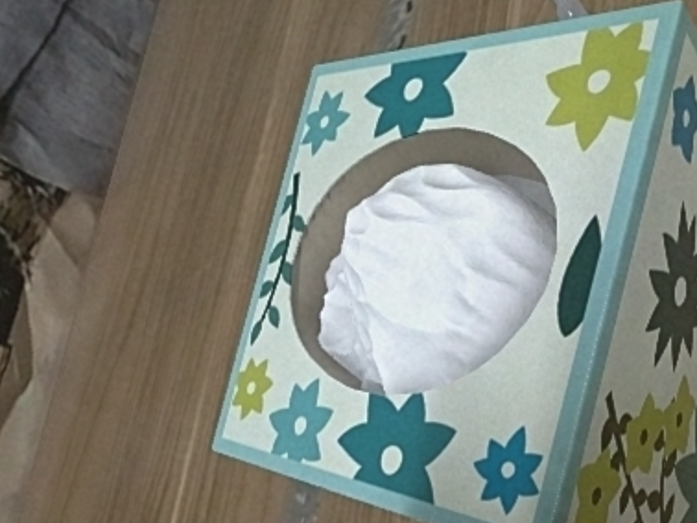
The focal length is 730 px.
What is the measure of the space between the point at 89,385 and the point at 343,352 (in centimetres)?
36.9

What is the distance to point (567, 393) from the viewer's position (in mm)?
128

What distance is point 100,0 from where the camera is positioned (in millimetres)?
607

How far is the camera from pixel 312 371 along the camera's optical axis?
0.597ft

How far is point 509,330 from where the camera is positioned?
0.489 ft

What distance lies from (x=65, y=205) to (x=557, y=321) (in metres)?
0.49

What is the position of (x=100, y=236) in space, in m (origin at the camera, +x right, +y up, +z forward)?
(-0.171, 0.013, 0.571)

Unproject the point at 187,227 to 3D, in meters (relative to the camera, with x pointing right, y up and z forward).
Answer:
(-0.097, 0.018, 0.497)

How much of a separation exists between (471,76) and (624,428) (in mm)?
89

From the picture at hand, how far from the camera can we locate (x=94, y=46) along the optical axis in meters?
0.60

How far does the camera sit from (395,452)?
0.15 meters

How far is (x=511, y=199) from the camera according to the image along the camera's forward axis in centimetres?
15.6

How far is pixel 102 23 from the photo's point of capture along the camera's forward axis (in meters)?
0.61

